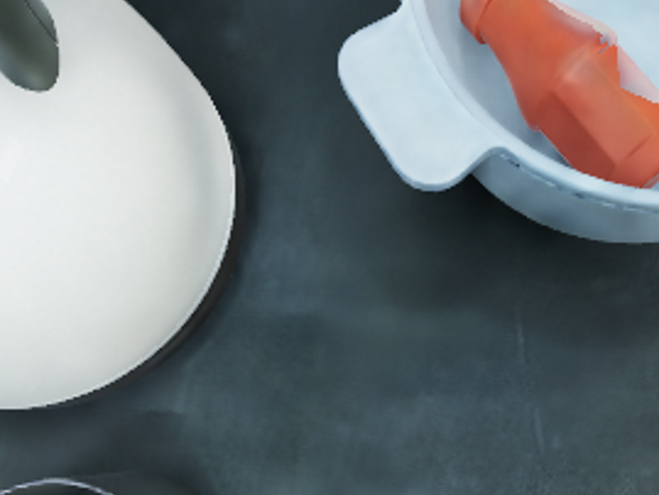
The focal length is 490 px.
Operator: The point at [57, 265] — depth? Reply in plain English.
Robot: Around 12.3 cm.
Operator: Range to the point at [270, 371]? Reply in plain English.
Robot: I'd estimate 15.4 cm.
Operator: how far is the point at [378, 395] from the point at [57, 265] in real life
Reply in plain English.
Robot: Close to 8.3 cm.
